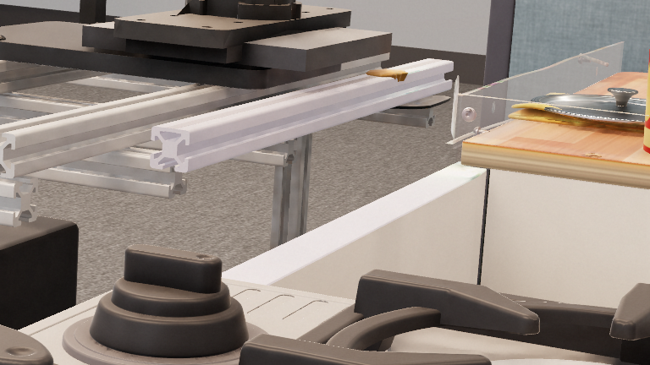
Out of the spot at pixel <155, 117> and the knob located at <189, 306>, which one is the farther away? spot at pixel <155, 117>
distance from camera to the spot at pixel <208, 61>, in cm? 87.5
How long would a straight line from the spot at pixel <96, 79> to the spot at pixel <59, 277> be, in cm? 27.0
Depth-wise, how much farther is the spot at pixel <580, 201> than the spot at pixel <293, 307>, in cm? 33.9
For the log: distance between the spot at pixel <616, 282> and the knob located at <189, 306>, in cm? 42.6
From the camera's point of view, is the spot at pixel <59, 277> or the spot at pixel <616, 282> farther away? spot at pixel <59, 277>
